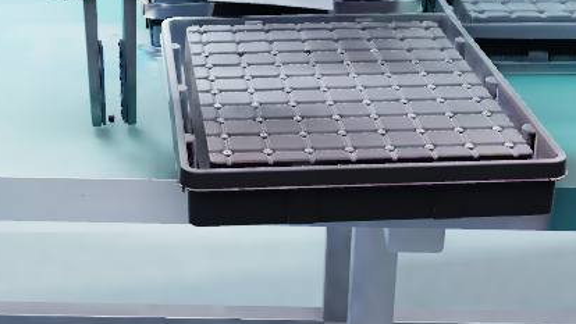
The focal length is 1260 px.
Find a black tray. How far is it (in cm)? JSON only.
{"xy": [252, 193], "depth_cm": 70.6}
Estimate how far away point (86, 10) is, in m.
0.794
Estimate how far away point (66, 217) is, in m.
0.783
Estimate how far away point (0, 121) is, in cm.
85.2
